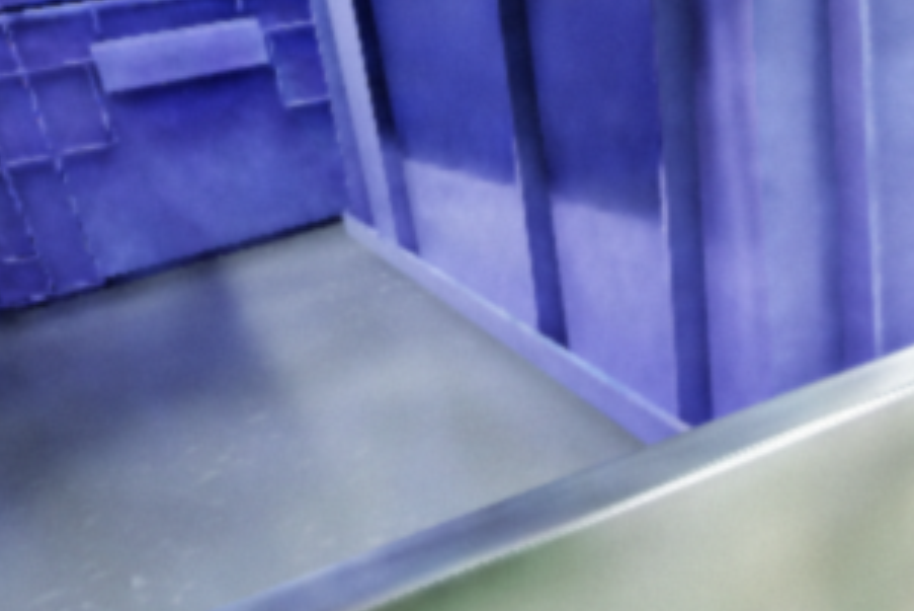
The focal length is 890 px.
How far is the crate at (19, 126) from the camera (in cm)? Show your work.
True span ≈ 16.9 cm
Edge pixels: (93, 0), (137, 279)
Span in the image = √((137 − 93)² + (279 − 0)²) = 282 px
Depth = focal length × true span ÷ span in the image = 890 × 16.9 ÷ 282 = 53.3 cm
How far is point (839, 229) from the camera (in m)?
0.228
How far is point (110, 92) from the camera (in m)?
0.549
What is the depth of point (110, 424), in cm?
38.2
